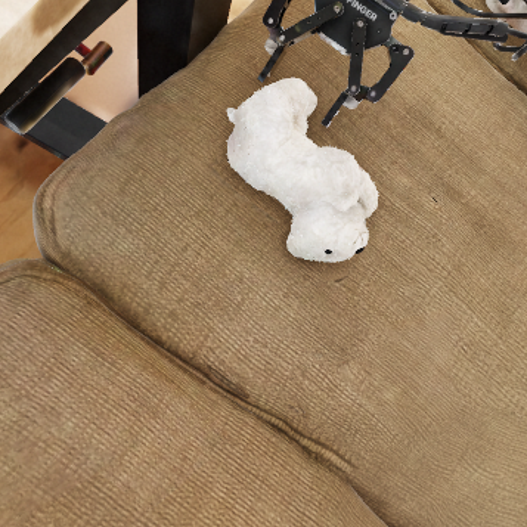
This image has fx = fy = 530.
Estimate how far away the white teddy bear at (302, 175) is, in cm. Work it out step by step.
Real size ≈ 16.6 cm
Edge pixels: (249, 96), (355, 253)
Size in pixels = √((355 − 249)² + (253 − 96)²) = 189 px
Depth = focal length × real size ÷ size in pixels = 530 × 16.6 ÷ 189 = 46.6 cm
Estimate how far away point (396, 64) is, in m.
0.493
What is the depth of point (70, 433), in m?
0.404
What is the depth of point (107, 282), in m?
0.479
